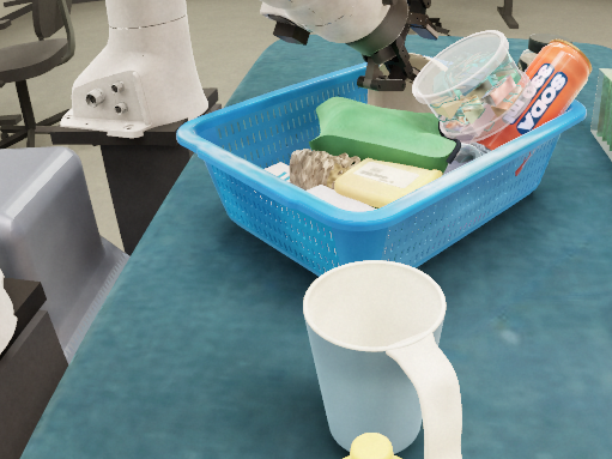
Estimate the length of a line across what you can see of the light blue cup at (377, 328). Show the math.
Actual size: about 12.3 cm
Edges: (367, 261), (398, 452)
Size in pixels = sqrt((398 - 367)^2 + (452 - 261)^2) = 193 px
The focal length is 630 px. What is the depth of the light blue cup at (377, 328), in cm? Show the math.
Distance = focal length * actual size / size in pixels = 630 * 12.3 / 193 = 40.2 cm
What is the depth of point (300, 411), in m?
0.419
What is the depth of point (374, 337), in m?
0.409
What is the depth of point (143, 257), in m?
0.577
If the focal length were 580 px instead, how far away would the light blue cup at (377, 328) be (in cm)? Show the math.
Distance = focal length * actual size / size in pixels = 580 * 12.3 / 193 = 37.0 cm
